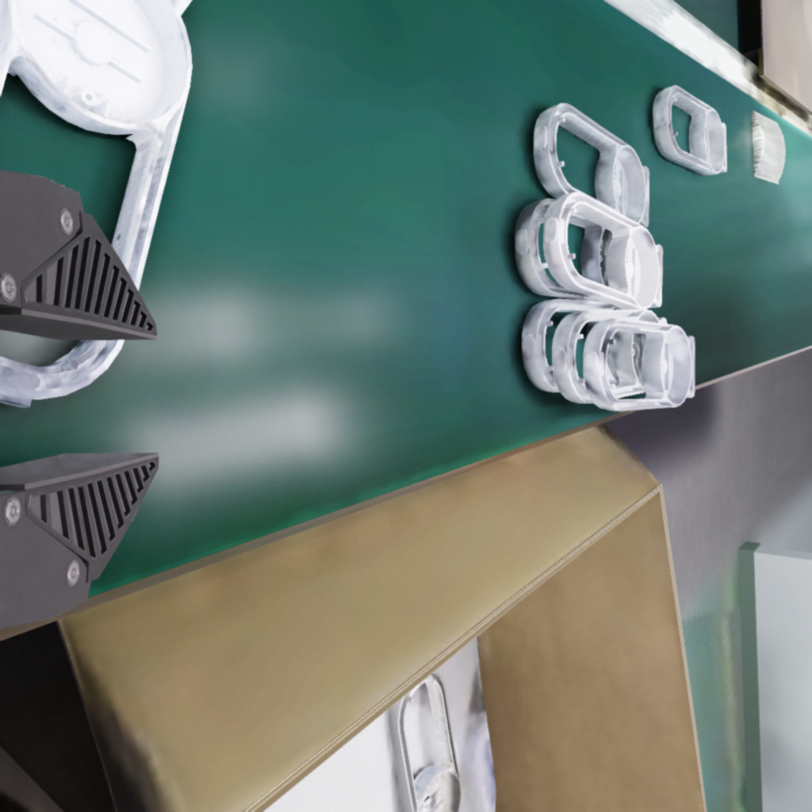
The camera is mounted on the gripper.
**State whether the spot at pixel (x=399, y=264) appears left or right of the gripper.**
right

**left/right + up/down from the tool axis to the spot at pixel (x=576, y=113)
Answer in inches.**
right 7.8 in and up 7.8 in

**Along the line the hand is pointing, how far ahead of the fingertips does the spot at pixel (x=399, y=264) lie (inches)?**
7.1 in

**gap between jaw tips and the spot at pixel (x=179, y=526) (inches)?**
3.7 in

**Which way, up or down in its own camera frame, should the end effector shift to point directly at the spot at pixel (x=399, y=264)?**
up

